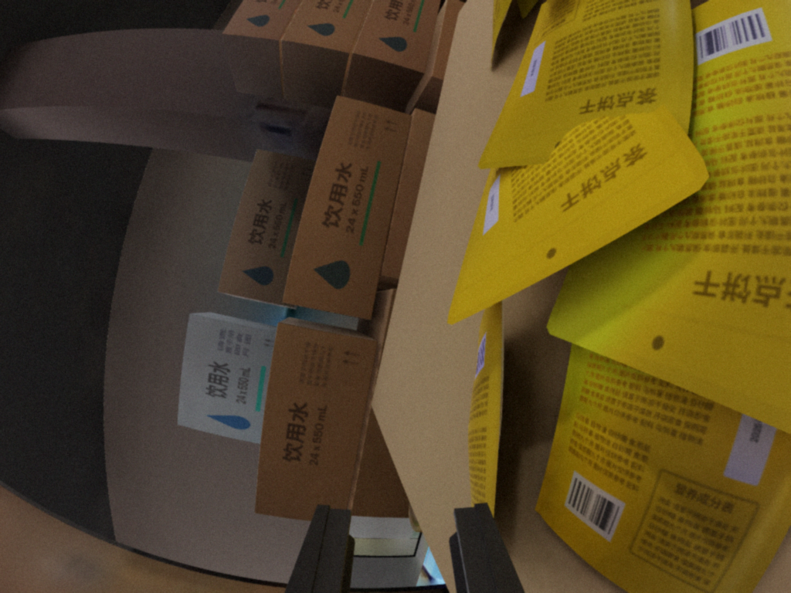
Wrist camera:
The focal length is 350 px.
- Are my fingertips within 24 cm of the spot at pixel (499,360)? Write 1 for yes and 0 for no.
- 1
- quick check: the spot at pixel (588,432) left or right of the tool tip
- Pretty sure it's right.
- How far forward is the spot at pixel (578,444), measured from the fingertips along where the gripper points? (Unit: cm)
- About 5.3 cm, forward only.
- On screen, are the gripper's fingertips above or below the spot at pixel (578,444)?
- In the image, the gripper's fingertips are below the spot at pixel (578,444).
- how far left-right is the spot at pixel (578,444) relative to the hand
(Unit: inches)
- About 3.9 in right, I think.
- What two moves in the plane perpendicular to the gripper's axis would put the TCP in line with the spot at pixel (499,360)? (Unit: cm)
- You'd move 5.6 cm right and 3.0 cm up.
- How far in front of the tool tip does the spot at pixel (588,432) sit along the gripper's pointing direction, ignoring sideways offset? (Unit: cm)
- Still 4.9 cm.
